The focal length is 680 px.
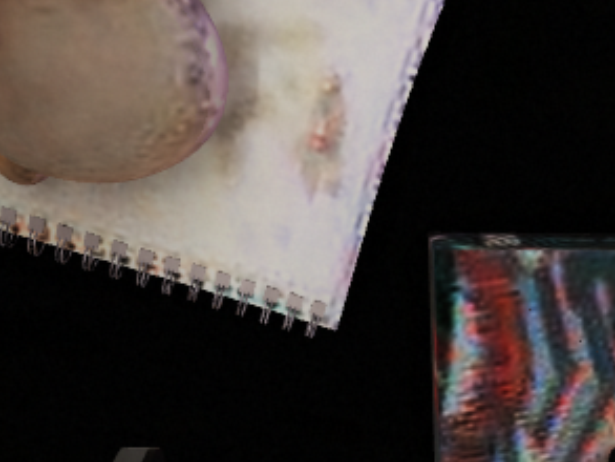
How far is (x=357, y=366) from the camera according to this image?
239mm

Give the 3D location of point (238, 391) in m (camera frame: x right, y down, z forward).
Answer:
(-0.025, 0.060, 0.245)

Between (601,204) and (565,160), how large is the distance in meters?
0.020

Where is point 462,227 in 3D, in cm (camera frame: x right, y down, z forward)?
(5.2, 0.0, 22.3)

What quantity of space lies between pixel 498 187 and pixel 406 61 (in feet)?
0.168

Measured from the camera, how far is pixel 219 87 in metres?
0.181

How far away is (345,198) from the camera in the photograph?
208mm

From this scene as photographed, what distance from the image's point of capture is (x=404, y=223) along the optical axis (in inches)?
8.80

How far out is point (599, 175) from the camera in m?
0.216

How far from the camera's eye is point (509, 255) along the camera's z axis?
20.5 cm

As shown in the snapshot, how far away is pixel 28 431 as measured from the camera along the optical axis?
254mm

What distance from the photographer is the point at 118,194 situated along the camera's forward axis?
0.703 ft

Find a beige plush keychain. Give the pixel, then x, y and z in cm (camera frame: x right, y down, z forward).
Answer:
[141, 64], at (-3.8, -3.7, 16.8)
